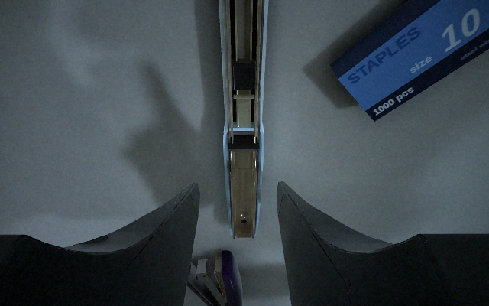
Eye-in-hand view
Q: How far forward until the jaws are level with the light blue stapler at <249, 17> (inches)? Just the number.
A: 0.6
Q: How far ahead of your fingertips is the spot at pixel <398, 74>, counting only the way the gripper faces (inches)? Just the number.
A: 0.3
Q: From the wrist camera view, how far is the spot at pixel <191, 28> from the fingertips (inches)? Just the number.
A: 2.9
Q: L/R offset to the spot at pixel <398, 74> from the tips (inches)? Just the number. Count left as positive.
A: -2.4
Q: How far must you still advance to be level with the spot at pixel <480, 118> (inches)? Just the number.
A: 0.7
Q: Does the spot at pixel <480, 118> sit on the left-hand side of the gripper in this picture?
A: no
